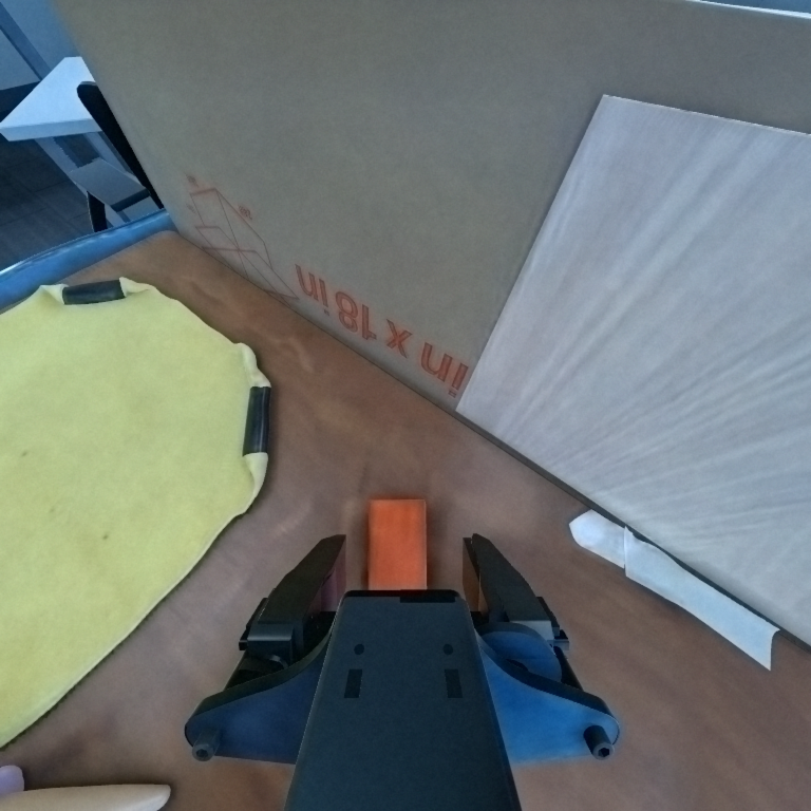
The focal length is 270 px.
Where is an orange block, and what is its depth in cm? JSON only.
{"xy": [398, 546], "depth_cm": 13.4}
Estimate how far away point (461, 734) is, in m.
0.037
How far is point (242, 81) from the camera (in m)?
0.125
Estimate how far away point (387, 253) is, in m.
0.137
